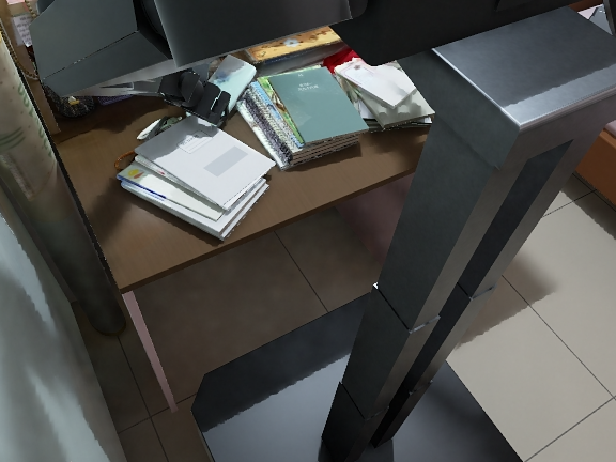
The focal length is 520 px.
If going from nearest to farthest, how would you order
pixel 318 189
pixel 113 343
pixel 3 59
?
1. pixel 3 59
2. pixel 318 189
3. pixel 113 343

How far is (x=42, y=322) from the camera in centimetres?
95.5

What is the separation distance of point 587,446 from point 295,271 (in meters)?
0.983

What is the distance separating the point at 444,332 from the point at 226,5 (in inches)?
22.25

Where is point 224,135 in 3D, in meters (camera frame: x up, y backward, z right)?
(0.189, -1.035, -0.166)

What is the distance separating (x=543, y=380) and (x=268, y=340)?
832mm

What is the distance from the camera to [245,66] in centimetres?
111.3

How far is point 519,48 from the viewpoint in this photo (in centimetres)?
40.3

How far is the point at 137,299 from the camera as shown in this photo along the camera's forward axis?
1637 millimetres

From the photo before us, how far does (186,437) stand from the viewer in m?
1.402

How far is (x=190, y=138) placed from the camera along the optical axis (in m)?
1.014

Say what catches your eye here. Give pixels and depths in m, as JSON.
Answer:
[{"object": "workbook", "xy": [154, 180], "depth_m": 0.957}, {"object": "green patterned notebook", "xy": [274, 98], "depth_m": 1.079}, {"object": "thin white notebook", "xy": [208, 151], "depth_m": 0.997}, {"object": "dark green notebook", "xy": [312, 99], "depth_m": 1.079}]

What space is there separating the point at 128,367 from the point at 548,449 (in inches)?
47.21

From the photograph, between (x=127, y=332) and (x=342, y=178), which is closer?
(x=342, y=178)

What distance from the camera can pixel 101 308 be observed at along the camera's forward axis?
142.1cm

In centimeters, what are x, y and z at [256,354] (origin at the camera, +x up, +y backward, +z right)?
(-30.6, -129.6, -12.8)

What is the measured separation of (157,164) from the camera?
95.4 cm

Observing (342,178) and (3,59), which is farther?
(342,178)
